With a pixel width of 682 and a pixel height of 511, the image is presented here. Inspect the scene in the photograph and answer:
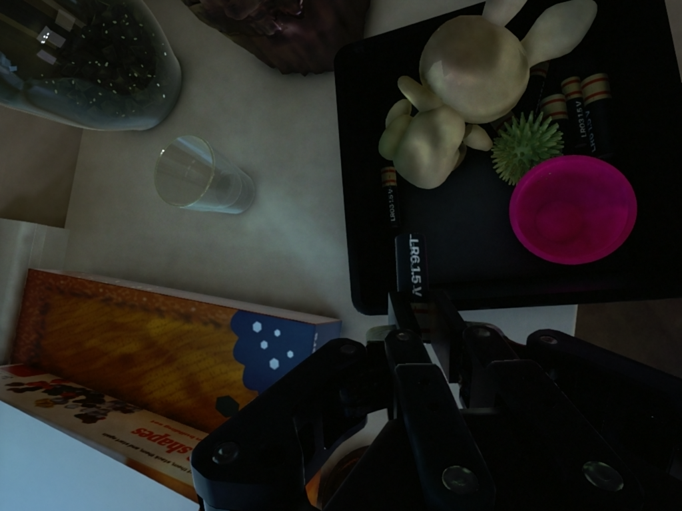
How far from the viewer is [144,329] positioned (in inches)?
10.88

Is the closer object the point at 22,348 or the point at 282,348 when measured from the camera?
the point at 282,348

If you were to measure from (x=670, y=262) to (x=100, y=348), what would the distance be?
14.38 inches

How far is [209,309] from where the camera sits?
0.26 m

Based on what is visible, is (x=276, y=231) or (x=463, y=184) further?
(x=276, y=231)

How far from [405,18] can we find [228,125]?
0.17m

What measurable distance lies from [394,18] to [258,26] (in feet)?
0.34

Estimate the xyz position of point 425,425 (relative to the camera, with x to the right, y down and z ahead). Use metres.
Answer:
(0.018, 0.035, 0.079)

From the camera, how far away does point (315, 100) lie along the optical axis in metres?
0.31

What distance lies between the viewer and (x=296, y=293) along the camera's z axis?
294mm

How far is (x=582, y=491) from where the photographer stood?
6.4 cm

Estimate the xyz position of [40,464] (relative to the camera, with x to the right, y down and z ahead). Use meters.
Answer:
(-0.160, 0.111, 0.203)

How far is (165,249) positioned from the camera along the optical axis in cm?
34.4

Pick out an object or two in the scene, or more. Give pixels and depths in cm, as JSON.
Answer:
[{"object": "small glass", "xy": [201, 167], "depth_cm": 29.9}, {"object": "toy bunny", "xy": [485, 55], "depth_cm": 19.3}, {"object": "pink cup", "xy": [577, 194], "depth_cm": 22.7}, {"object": "battery", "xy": [393, 207], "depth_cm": 26.1}, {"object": "spiky ball", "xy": [535, 143], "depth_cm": 21.5}]

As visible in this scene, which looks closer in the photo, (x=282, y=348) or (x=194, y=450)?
(x=194, y=450)

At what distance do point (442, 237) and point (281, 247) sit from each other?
12.4 cm

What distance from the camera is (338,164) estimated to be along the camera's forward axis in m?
0.29

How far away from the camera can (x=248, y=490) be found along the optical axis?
0.07m
